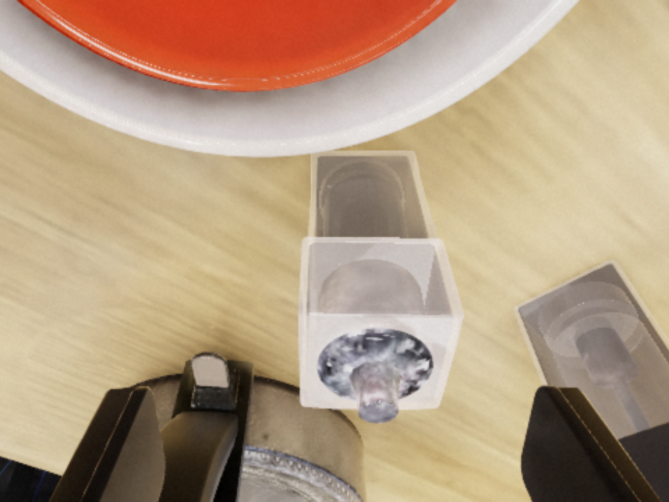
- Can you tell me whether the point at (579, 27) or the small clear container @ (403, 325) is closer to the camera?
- the small clear container @ (403, 325)
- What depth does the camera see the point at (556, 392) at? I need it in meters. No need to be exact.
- 0.09 meters
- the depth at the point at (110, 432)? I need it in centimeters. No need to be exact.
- 8 centimeters
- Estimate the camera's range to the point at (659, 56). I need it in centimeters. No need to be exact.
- 16 centimeters
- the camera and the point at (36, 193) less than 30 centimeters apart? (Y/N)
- Y
